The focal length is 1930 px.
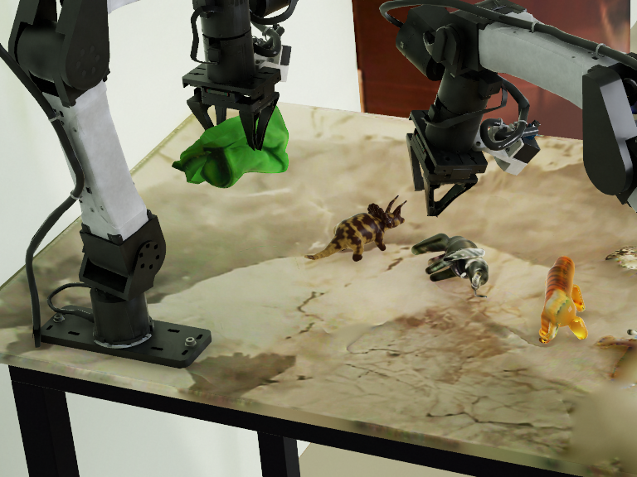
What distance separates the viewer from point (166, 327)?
2232mm

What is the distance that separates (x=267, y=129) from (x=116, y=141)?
0.257 meters

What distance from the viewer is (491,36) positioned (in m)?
2.053

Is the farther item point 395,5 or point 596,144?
point 395,5

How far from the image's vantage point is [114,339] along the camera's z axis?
7.221 ft

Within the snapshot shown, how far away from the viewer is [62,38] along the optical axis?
1999 mm

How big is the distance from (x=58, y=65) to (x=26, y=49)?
5.0 cm

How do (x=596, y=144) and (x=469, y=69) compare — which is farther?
(x=469, y=69)

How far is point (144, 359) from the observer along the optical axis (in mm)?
2189

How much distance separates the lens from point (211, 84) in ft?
7.325

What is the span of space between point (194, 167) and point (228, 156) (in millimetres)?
42

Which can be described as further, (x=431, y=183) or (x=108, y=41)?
(x=431, y=183)

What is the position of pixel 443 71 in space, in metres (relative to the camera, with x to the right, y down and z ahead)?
(0.141, -0.189, 2.188)

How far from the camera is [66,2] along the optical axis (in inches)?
78.48

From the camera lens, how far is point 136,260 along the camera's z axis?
7.078 ft

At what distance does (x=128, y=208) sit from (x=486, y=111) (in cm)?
41.0

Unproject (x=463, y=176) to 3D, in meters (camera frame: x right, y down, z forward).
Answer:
(0.164, -0.070, 2.195)
